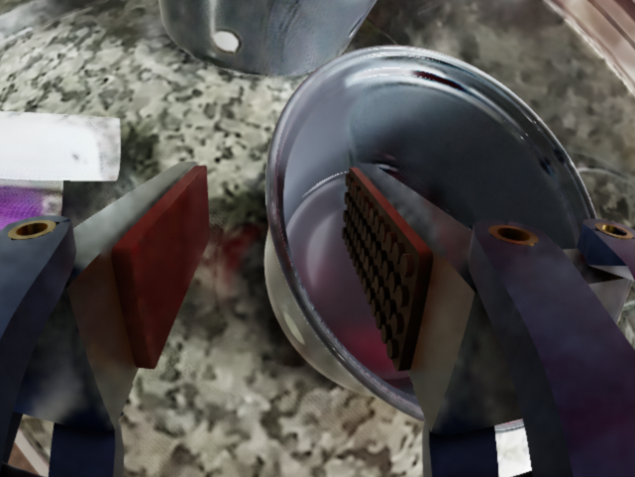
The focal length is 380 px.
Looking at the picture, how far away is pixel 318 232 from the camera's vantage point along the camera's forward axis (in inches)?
6.77

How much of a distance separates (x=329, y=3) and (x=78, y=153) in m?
0.127

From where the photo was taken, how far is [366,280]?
7.3 centimetres

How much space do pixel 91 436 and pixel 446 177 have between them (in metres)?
0.186

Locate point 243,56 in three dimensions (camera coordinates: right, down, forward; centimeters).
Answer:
(-3.8, -9.3, 17.7)

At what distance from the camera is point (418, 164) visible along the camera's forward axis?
0.621 feet

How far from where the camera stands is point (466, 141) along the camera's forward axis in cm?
16.7

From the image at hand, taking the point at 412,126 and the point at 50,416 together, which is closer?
the point at 50,416

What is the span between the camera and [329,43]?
0.184 m

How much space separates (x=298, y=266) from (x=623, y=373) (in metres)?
0.149

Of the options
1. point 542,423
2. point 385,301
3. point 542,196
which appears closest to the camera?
point 542,423

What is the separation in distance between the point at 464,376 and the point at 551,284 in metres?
0.017

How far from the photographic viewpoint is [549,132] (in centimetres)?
14.0

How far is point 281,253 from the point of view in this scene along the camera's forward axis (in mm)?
86

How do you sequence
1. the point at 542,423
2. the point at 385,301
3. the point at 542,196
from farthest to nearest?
the point at 542,196 → the point at 385,301 → the point at 542,423

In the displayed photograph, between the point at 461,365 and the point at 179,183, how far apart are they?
0.062 m

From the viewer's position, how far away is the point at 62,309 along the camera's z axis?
0.033 m

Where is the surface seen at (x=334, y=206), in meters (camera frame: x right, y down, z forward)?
(0.008, -0.015, 0.179)

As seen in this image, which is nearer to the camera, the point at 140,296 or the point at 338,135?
the point at 140,296

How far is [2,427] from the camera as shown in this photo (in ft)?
0.049

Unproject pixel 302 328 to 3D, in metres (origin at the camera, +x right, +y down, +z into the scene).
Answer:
(-0.004, 0.027, 0.110)

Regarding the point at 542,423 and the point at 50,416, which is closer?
the point at 542,423

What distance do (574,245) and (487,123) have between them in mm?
66
